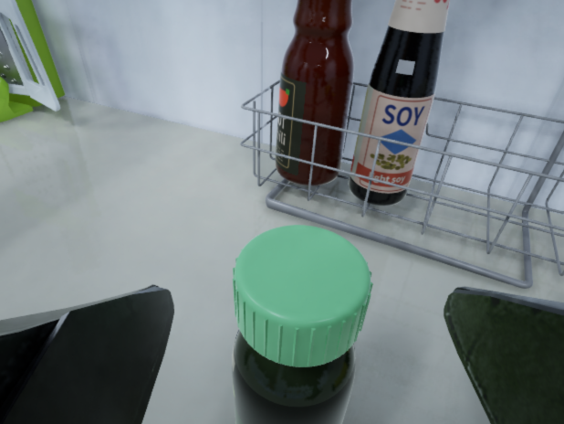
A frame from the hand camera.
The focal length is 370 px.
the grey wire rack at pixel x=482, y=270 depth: 10.4 in
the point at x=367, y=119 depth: 10.5 in
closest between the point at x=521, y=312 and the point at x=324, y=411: The point at x=521, y=312
